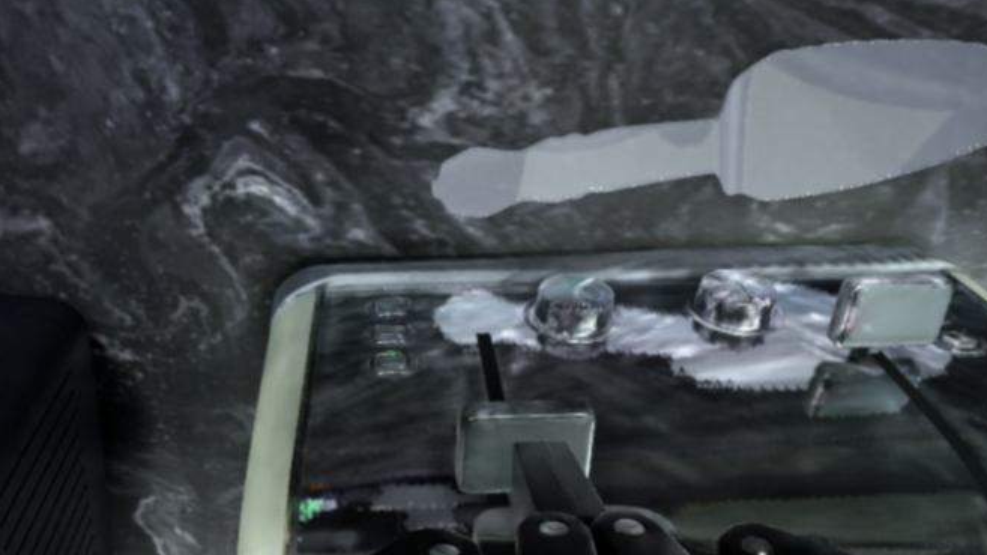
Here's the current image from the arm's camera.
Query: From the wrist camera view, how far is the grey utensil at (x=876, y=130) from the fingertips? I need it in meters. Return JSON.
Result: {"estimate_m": 0.214}
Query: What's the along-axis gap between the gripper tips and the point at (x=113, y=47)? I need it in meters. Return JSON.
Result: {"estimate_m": 0.125}
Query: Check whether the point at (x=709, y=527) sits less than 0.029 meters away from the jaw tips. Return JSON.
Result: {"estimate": false}
